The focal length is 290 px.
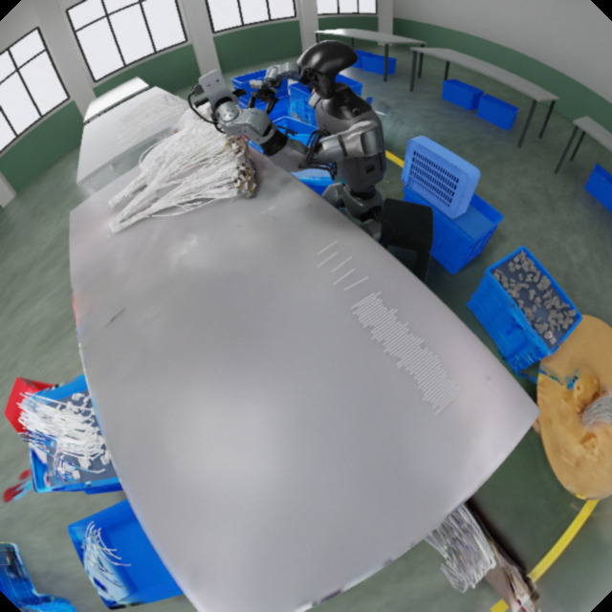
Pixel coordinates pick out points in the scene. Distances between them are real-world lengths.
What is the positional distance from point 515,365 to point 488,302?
392 mm

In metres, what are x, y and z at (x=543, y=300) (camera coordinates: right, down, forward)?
(1.234, -0.027, 1.141)

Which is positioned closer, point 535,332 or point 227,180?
point 227,180

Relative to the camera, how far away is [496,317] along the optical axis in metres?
1.297

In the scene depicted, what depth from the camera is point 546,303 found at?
1.101m

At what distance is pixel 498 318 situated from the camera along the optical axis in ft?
4.213

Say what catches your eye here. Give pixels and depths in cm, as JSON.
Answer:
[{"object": "blue crate", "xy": [546, 319], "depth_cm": 108.8}, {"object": "basket", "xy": [459, 182], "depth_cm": 120.3}]

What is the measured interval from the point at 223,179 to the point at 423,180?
1.090 meters

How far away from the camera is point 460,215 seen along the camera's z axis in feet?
4.596

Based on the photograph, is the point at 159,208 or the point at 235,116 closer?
the point at 235,116

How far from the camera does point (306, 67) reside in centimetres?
48.9

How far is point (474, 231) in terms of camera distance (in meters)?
1.336

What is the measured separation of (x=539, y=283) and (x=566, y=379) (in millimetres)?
560

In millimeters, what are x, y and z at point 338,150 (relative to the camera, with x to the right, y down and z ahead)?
(76, -356, 592)

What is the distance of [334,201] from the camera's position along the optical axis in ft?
3.432

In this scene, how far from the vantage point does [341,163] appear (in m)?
0.762

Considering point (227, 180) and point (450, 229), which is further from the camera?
point (450, 229)

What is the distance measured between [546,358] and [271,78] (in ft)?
5.919
